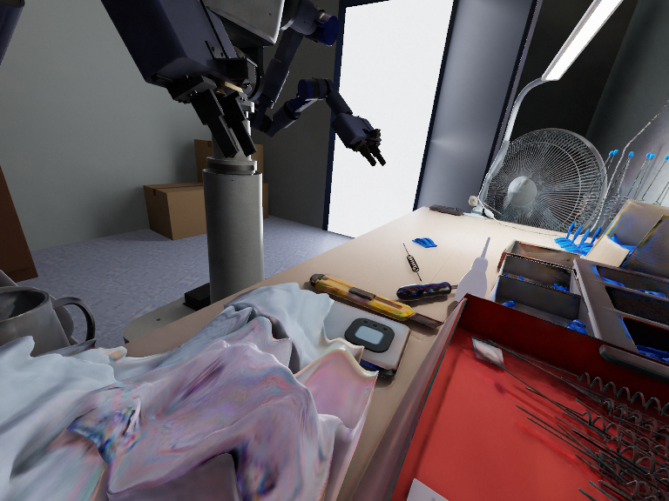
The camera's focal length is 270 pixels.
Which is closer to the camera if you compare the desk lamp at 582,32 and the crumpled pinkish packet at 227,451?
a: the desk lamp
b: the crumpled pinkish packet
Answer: b
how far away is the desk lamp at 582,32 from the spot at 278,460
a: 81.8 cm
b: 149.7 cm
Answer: a
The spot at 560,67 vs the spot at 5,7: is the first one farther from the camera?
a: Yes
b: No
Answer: a
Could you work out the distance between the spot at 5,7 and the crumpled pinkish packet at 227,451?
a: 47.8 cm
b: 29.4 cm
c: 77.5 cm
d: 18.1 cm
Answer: a
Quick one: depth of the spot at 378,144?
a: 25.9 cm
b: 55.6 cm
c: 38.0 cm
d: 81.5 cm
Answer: d
